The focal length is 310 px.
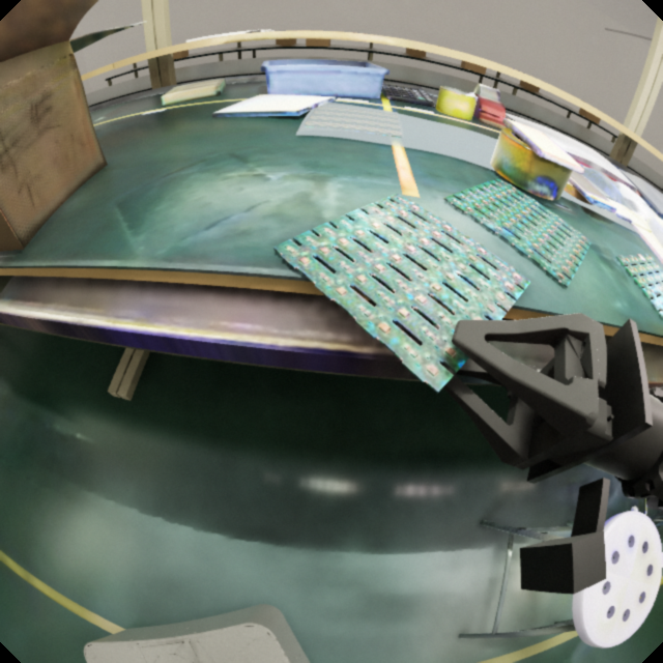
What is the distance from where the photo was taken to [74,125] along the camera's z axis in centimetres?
23.0

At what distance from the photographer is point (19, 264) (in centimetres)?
19.5

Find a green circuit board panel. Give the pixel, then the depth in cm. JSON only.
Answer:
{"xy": [500, 283], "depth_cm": 19.6}

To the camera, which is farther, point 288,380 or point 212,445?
point 288,380

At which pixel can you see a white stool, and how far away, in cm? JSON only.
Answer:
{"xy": [618, 527], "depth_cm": 34.8}

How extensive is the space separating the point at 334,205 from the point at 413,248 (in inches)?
3.13

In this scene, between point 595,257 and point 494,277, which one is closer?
point 494,277

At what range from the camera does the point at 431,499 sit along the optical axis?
0.79 meters

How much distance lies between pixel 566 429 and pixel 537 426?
0.05 m

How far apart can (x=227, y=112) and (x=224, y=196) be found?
0.970 ft

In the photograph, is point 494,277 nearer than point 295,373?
Yes

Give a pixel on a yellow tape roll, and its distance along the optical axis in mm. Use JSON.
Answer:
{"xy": [515, 151], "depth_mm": 285}

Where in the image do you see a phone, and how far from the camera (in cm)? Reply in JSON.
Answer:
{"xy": [531, 136], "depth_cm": 28.6}

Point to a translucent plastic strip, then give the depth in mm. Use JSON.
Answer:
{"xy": [325, 117], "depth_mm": 382}

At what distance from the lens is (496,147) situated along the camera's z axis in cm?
31.8

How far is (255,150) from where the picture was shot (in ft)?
1.03

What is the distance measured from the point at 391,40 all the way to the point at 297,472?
3.804 feet

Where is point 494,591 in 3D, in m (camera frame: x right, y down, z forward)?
(0.480, 0.763, 0.606)

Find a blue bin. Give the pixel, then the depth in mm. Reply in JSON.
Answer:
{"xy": [366, 77], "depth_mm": 486}

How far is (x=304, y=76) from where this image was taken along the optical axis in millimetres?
472

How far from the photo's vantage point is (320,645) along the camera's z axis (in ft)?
1.72

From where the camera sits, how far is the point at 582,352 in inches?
4.87

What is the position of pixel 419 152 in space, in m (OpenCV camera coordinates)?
(0.110, -0.224, 0.338)
